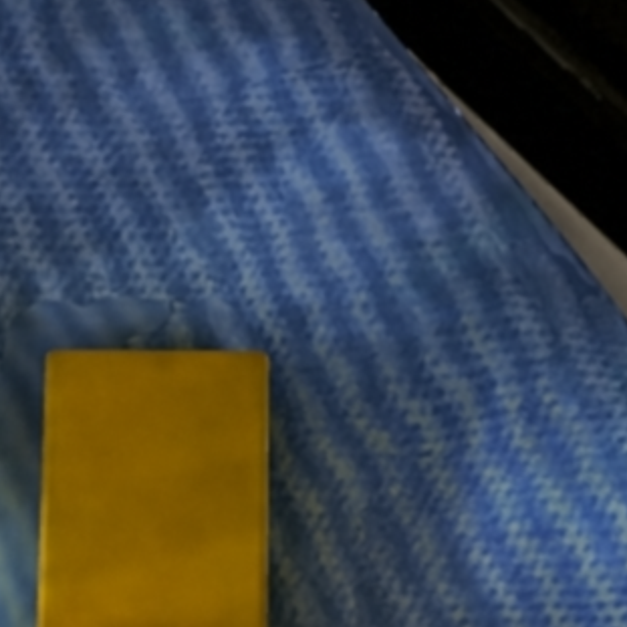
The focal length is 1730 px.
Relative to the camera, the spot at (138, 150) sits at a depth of 23.4 centimetres.
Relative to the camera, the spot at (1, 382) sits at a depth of 23.1 centimetres.
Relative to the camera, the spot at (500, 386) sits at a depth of 23.7 centimetres.
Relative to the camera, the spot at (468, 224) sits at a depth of 24.0 centimetres.
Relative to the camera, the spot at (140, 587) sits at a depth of 20.3 centimetres.
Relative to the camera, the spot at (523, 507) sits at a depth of 23.4 centimetres.
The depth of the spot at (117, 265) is 23.2 centimetres.
